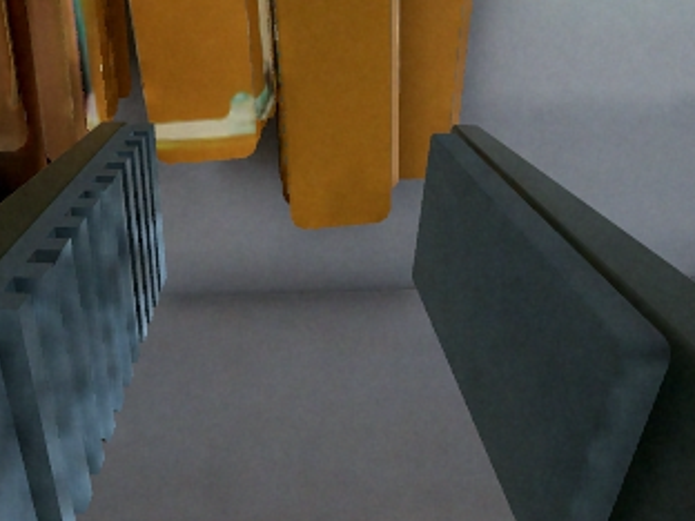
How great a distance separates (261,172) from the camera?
172mm

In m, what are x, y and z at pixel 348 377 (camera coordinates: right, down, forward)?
(-0.002, 0.031, 0.158)

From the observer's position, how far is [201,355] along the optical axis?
0.162 metres

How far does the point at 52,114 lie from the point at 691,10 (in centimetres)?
17.3

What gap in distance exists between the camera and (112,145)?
0.061 meters

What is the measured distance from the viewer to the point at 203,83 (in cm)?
12.3

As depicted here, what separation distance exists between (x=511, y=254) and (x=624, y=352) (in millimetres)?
16

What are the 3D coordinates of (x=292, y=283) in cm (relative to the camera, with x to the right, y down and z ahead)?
(-2.1, 0.7, 19.1)

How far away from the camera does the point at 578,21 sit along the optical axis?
167 mm

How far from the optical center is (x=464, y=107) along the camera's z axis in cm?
17.3

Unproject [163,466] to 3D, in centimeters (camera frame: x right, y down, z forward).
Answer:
(-4.4, 4.6, 12.7)

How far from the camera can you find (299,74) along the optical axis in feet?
0.414

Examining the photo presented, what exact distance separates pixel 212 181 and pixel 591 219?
0.451 feet

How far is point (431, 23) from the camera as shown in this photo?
0.144 meters

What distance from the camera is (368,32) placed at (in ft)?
0.410
